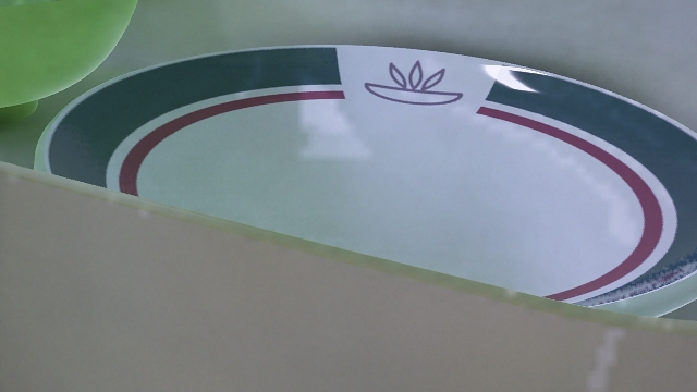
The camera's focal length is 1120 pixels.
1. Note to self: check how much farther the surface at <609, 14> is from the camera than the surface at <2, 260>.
20.2 cm
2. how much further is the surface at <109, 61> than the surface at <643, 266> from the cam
17.0 cm
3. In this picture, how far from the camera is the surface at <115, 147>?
31.7 cm
